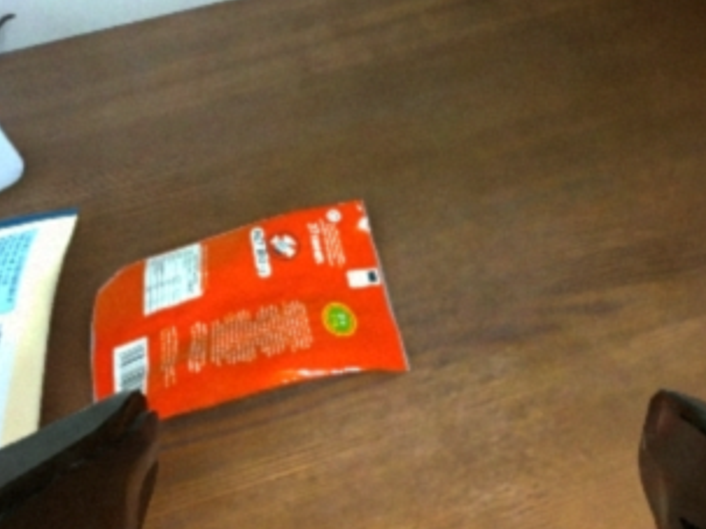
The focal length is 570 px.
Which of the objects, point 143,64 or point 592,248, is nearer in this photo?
point 592,248

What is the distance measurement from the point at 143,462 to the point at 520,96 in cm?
39.8

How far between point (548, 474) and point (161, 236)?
0.873ft

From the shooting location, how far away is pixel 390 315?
31.8 cm

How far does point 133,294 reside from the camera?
0.324 metres

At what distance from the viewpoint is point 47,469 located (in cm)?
6.0

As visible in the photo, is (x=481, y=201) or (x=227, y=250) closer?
(x=227, y=250)

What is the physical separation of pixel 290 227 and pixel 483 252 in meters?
0.115

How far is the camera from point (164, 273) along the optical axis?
32.8 centimetres

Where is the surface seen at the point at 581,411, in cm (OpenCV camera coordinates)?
(11.2, 7.1, 27.6)

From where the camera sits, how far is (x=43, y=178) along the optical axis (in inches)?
16.62

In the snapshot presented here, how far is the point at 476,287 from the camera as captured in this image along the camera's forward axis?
32.4 cm

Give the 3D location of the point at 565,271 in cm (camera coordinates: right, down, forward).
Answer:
(12.3, 0.3, 32.2)

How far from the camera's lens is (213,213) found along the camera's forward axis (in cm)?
38.2

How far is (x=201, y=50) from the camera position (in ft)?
1.625

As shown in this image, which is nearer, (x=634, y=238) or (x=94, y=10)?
(x=634, y=238)

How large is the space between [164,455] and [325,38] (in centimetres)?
35.3
